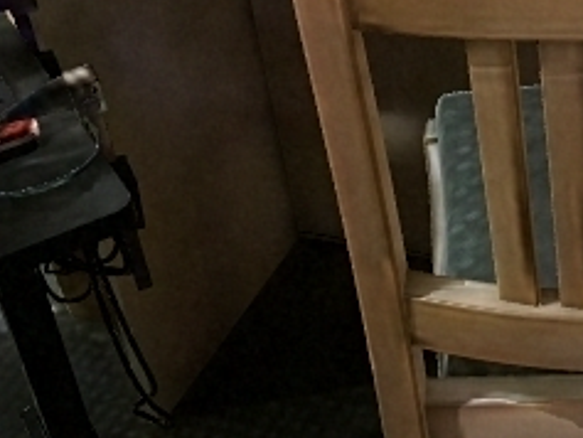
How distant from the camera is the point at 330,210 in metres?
2.327

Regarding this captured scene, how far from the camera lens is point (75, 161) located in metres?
1.300

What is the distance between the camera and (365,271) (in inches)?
42.15

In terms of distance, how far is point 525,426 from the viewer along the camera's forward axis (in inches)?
45.98

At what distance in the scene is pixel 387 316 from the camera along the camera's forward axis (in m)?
1.097

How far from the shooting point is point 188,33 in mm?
1999

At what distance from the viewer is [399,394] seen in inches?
45.12

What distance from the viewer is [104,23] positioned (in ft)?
5.982

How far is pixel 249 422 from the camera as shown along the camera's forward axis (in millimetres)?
2068
